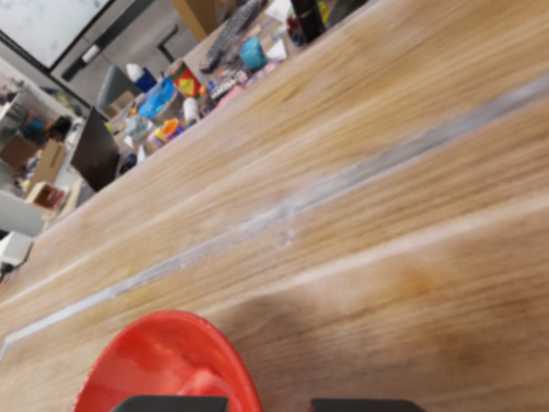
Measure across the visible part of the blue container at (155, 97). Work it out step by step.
Actual size ≈ 14.0 cm
Edges: (138, 112), (173, 83)
Size in the image = √((173 − 138)² + (112 − 83)²) = 45 px
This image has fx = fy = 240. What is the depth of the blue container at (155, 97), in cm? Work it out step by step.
Distance = focal length × actual size / size in the image = 240 × 14.0 / 45 = 74.7 cm
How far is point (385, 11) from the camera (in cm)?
30.4
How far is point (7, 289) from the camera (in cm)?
59.9
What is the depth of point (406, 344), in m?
0.164
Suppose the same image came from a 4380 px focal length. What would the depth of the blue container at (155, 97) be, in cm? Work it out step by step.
Distance = focal length × actual size / size in the image = 4380 × 14.0 / 45 = 1362.7 cm
